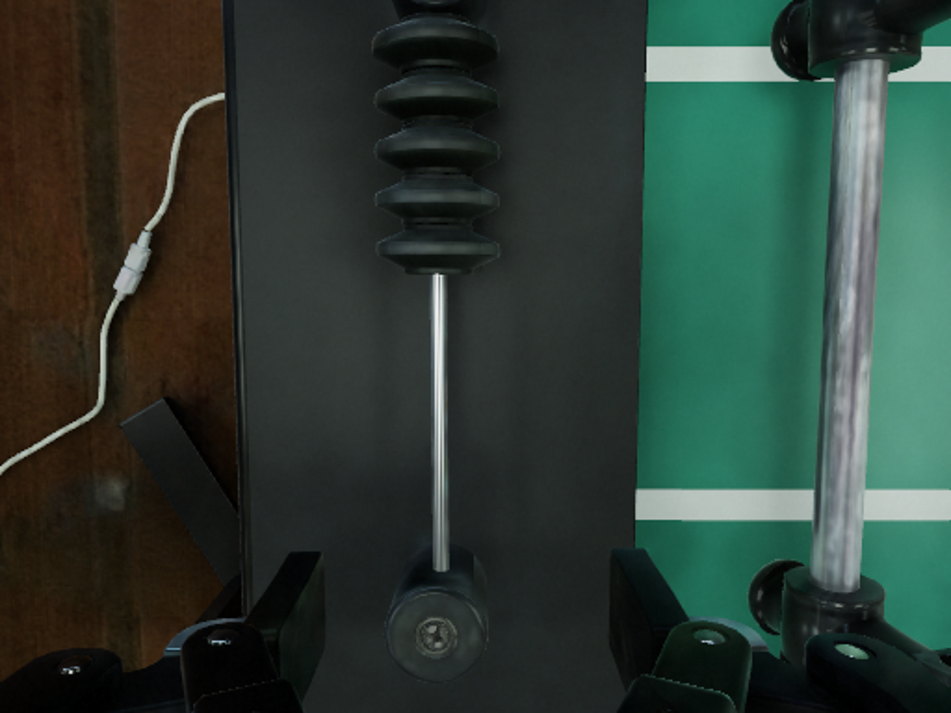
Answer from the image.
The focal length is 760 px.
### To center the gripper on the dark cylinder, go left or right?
Left.

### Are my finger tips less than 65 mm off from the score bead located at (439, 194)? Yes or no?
No.

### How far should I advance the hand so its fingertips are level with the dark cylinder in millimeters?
25 mm.

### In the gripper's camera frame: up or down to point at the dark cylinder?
Down.

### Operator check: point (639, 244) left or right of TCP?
Right.

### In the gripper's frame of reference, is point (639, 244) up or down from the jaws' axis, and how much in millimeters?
Up 76 mm.

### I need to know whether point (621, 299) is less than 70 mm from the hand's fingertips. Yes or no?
No.

